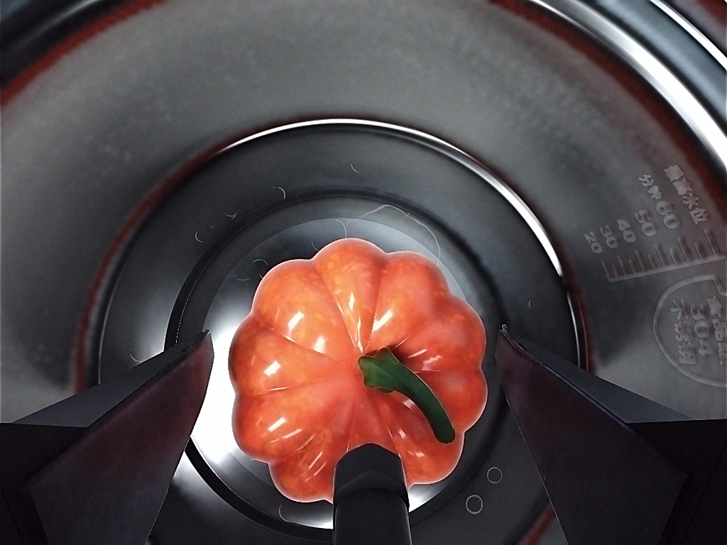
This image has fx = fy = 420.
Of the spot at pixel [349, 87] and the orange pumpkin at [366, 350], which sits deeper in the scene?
the spot at pixel [349, 87]
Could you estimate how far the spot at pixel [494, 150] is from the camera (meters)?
0.17 meters
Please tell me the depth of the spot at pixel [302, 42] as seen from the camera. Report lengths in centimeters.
13 centimeters
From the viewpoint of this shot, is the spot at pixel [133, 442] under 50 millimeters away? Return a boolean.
false
